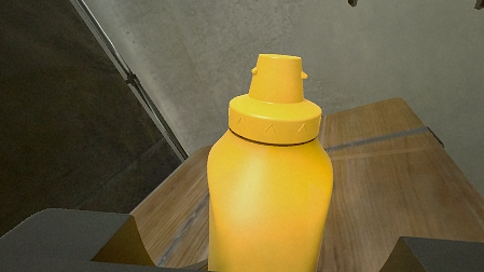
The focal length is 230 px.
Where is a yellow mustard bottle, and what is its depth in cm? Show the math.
Position in the image: (249, 217)
Edges: (210, 199), (330, 199)
Span in the image = 330 - 210 = 120 px
True span ~ 4.5 cm
Depth = focal length * true span / span in the image = 230 * 4.5 / 120 = 8.6 cm
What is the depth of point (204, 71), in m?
0.81
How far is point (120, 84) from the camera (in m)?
0.75
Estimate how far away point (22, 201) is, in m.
0.47
